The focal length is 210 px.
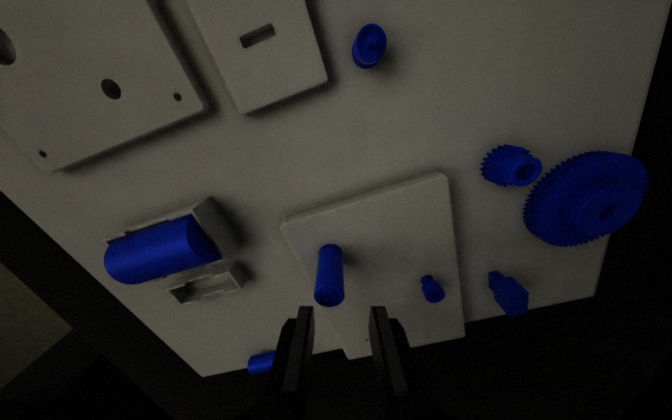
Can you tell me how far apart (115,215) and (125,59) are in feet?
0.34

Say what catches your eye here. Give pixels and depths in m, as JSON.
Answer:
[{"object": "blue thick cylinder", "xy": [151, 263], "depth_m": 0.121}, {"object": "blue short cylinder", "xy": [366, 45], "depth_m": 0.093}, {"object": "blue block", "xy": [507, 297], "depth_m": 0.146}]

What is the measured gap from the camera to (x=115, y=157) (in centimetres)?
12.8

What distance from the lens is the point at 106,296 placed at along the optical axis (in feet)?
0.62

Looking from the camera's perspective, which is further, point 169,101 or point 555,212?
point 555,212

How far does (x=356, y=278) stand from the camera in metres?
0.15

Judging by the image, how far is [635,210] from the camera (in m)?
0.12

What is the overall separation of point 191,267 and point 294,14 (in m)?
0.14

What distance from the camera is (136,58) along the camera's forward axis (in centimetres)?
10.0

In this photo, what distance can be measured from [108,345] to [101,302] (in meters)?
0.07

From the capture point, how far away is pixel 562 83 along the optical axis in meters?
0.11

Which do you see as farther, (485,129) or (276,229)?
(276,229)

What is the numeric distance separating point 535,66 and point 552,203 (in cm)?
7.9

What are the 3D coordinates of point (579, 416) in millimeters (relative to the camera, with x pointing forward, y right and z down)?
(284, 328, 279)

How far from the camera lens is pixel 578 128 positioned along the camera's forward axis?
12.1 cm

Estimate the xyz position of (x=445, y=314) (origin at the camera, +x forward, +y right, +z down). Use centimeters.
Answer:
(16.8, 8.7, 8.3)

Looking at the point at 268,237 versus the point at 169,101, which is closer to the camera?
the point at 169,101

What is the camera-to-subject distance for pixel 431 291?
0.14 m
